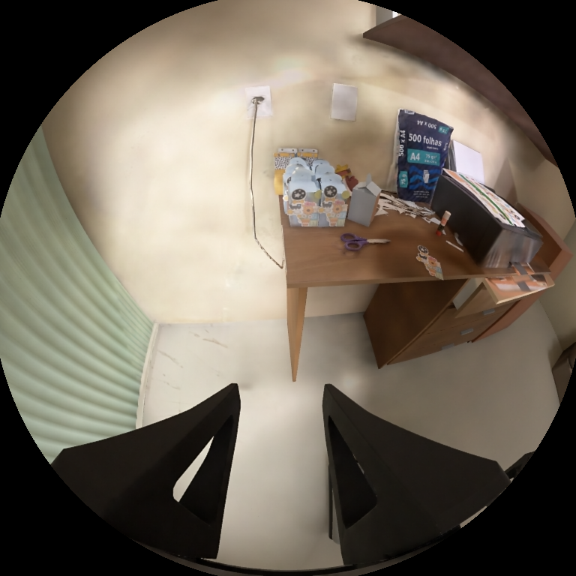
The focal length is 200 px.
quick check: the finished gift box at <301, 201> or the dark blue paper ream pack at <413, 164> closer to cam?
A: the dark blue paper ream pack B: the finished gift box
B
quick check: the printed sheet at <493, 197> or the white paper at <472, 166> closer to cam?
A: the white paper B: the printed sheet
B
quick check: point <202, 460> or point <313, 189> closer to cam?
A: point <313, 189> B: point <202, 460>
A
